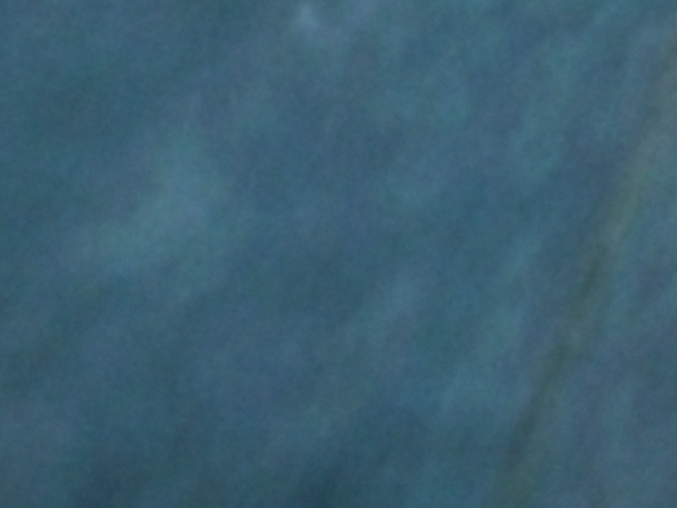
### Which one is deeper in the image, the point at <168, 16> or the point at <602, 37>?
point at <602, 37>

### Which one is deeper in the image, the point at <658, 462> or the point at <131, 101>?
point at <658, 462>

### Which one is deeper in the image, the point at <630, 244> or the point at <287, 169>?
point at <630, 244>

